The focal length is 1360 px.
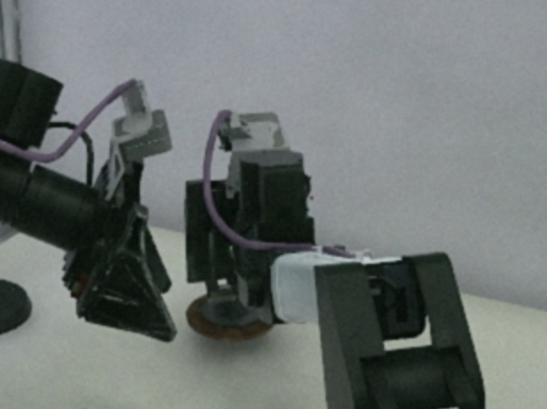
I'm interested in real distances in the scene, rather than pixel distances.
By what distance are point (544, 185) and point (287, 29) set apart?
1.081ft

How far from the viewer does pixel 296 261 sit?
106.6 cm

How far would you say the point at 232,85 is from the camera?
1.569 metres

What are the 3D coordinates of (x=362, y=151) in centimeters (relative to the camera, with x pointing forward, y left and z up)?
(152.6, -9.9, 6.0)

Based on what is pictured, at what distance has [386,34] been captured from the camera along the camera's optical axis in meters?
1.464

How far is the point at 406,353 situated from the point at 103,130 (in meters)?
0.843

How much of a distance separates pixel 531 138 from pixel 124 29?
0.500 metres

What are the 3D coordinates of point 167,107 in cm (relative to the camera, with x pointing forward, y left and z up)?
(161.8, 12.7, 11.6)

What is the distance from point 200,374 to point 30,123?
386 mm

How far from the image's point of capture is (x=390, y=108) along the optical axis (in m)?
1.492

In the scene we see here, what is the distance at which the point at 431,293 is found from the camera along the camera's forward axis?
916 mm

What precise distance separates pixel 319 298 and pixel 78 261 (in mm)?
252

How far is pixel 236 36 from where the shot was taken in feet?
5.066

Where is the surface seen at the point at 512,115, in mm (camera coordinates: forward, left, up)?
(1435, -251, 93)

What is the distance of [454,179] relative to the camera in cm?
148.9

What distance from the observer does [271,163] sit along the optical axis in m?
1.167

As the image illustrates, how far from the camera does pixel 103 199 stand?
3.540 feet
